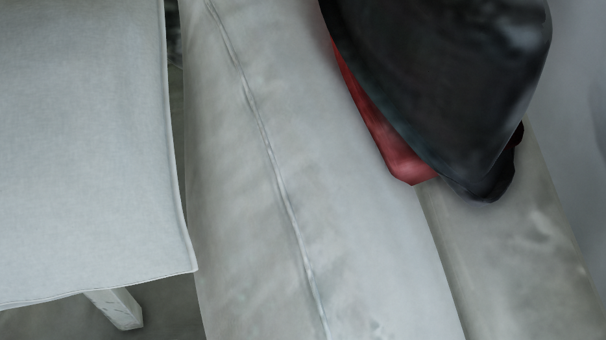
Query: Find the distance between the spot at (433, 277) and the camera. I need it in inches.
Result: 24.0 inches
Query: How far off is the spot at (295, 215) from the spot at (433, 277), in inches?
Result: 4.6 inches
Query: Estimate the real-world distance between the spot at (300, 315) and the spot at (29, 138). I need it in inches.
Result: 10.3 inches
